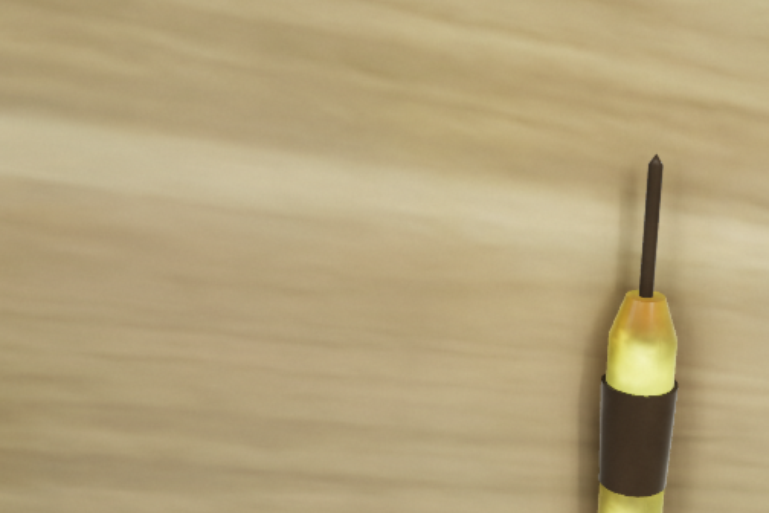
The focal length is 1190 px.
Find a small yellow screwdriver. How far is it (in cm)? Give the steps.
Pixel: (632, 365)
Edges: (599, 450), (669, 454)
Size in pixels = sqrt((669 - 599)^2 + (454 - 450)^2) = 70 px
Physical size ≈ 1.3 cm
Distance from the camera = focal length * physical size / size in pixels = 1190 * 1.3 / 70 = 22.1 cm
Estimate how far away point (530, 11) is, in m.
0.193
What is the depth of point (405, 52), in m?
0.195
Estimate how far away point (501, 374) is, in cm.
21.7
